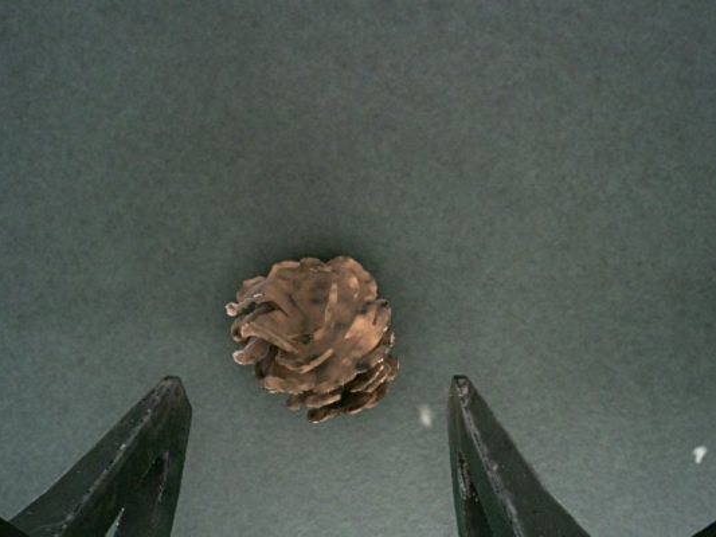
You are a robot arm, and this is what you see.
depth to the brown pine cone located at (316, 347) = 12.1 cm
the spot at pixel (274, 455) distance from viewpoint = 15.3 cm
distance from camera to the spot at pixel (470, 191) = 14.8 cm
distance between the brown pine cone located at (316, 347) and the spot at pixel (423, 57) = 9.1 cm
